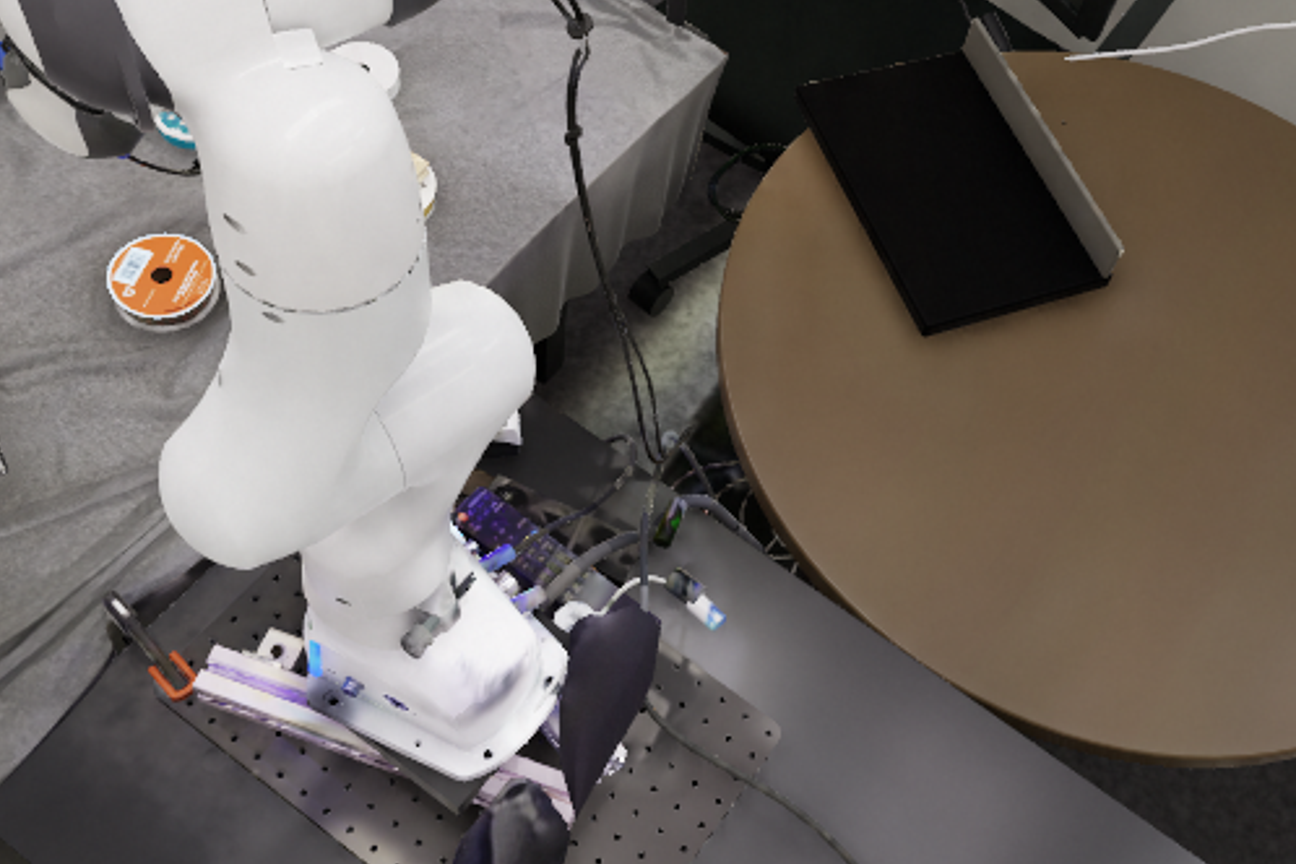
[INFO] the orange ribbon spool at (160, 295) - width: 0.1 metres
